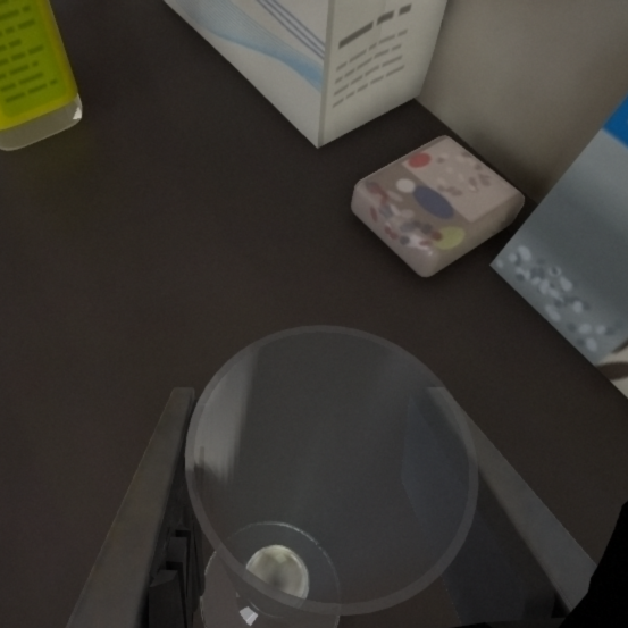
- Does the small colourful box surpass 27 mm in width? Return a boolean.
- True
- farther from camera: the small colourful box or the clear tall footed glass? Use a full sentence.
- Between the small colourful box and the clear tall footed glass, the more distant from the lens is the small colourful box.
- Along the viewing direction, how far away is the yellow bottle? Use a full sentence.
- From where the picture was taken, the yellow bottle is about 248 mm away.
